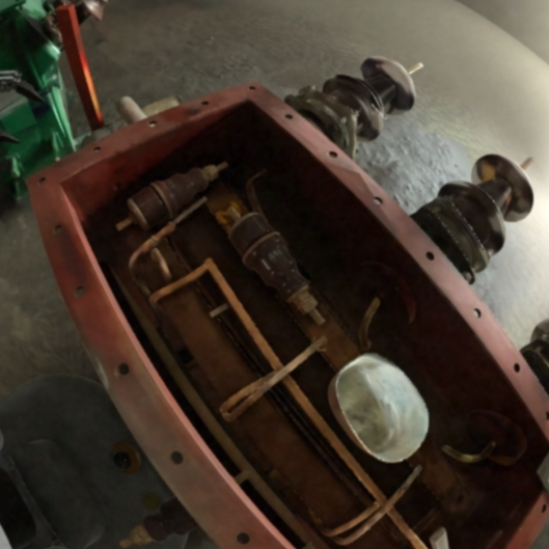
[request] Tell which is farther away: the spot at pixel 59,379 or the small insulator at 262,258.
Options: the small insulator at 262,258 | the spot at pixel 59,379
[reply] the spot at pixel 59,379
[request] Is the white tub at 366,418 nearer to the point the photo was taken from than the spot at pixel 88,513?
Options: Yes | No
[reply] Yes
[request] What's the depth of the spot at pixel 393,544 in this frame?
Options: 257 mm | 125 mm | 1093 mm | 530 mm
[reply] 257 mm
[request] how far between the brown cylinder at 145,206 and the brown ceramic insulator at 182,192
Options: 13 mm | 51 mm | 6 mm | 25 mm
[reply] 51 mm
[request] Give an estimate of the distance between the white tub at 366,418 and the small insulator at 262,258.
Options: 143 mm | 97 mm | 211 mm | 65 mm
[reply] 211 mm
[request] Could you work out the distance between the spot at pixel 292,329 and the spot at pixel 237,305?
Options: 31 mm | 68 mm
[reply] 68 mm
